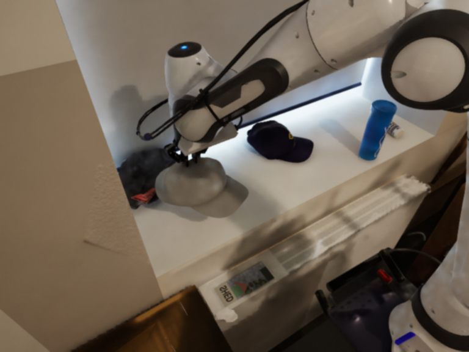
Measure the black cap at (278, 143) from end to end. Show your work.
True size: about 25.0 cm
Edges: (251, 128), (306, 159)
Size in the image = sqrt((306 - 251)^2 + (159 - 128)^2) = 63 px
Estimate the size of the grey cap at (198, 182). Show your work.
True size: about 26.0 cm
Edges: (161, 171), (246, 198)
Size in the image = sqrt((246 - 161)^2 + (198 - 171)^2) = 89 px
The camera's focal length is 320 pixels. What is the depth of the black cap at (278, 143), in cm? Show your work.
Distance = focal length * true size / size in the image = 320 * 25.0 / 63 = 127.0 cm
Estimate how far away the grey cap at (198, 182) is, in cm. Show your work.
Distance = focal length * true size / size in the image = 320 * 26.0 / 89 = 93.5 cm
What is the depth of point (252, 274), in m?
1.02
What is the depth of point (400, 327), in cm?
67.7
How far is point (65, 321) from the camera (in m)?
0.76
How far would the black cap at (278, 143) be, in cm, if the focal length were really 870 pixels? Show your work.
Distance = focal length * true size / size in the image = 870 * 25.0 / 63 = 345.2 cm
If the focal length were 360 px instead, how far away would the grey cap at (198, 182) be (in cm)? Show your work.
Distance = focal length * true size / size in the image = 360 * 26.0 / 89 = 105.2 cm
